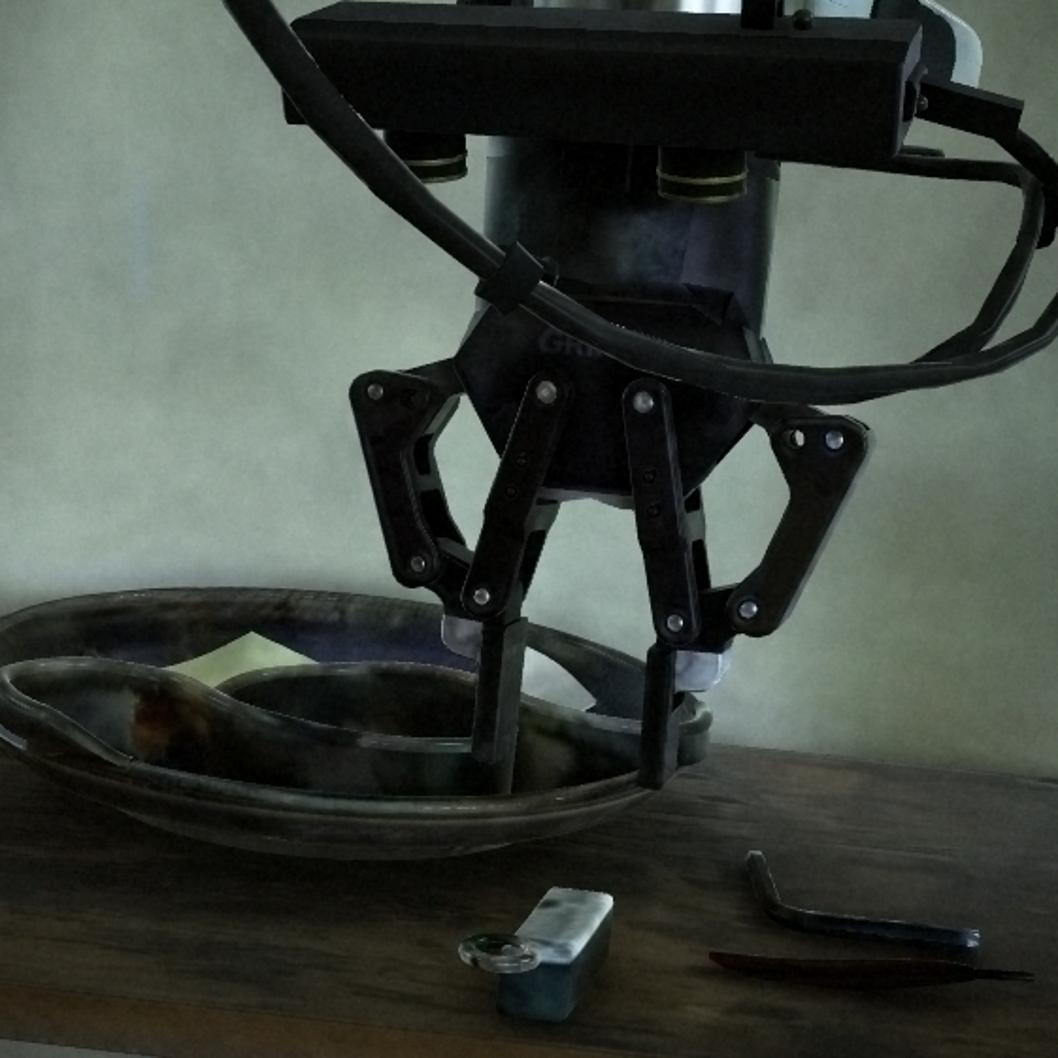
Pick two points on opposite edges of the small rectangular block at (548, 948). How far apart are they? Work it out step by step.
Physical size ≈ 2.6 cm
Endpoints: (530, 916), (578, 1001)
Apparent size = √((578 − 530)² + (1001 − 916)²) = 98 px
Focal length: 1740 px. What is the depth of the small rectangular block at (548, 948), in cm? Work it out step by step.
Distance from the camera = focal length × physical size / apparent size = 1740 × 2.6 / 98 = 46.2 cm
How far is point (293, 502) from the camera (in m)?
0.802
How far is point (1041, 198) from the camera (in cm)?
33.9
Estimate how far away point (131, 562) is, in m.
0.809
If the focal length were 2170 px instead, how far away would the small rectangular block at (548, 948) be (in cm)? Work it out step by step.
Distance from the camera = focal length × physical size / apparent size = 2170 × 2.6 / 98 = 57.6 cm
